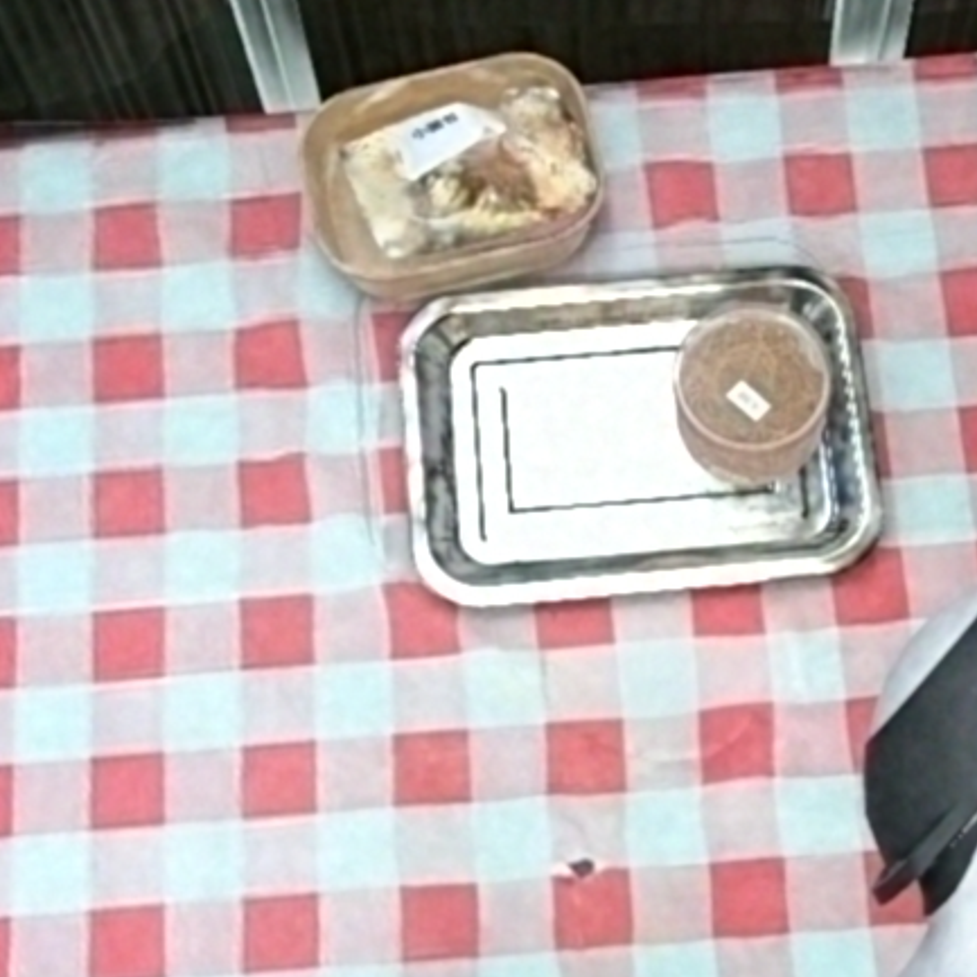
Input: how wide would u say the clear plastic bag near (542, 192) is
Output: 0.08 m.
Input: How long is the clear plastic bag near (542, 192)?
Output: 0.14 m.
